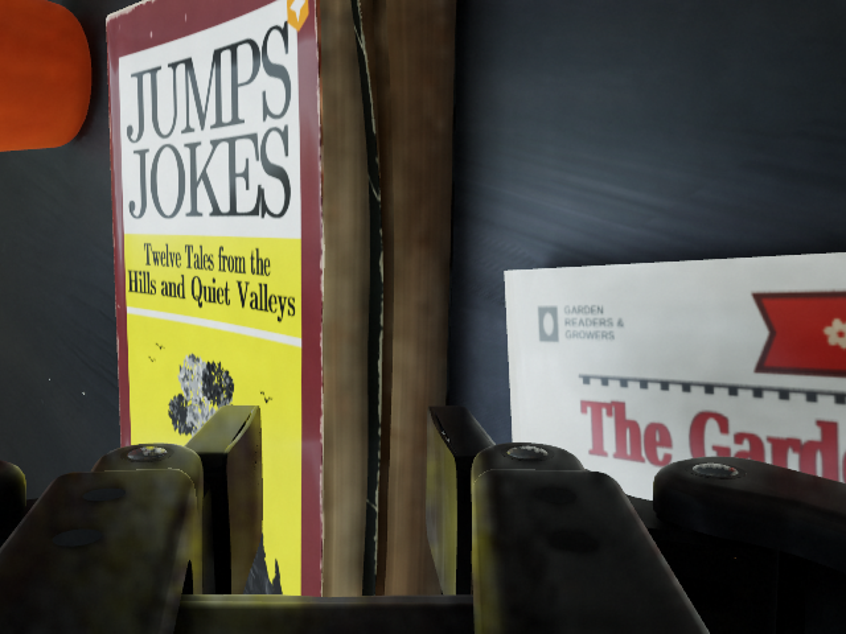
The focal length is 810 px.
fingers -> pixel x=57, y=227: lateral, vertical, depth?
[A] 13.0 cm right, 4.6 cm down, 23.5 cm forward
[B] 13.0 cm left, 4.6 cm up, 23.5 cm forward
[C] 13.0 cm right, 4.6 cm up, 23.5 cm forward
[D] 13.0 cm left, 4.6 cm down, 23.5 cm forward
B
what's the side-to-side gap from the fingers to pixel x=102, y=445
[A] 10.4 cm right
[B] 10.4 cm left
B
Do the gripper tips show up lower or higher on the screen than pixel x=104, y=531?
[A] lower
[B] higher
B
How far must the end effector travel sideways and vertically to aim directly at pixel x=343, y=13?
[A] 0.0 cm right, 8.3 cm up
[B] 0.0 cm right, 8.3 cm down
A
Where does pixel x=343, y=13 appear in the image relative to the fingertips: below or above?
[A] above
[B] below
A
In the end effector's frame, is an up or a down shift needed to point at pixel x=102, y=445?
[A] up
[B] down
B
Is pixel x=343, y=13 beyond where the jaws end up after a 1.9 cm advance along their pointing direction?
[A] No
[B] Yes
B
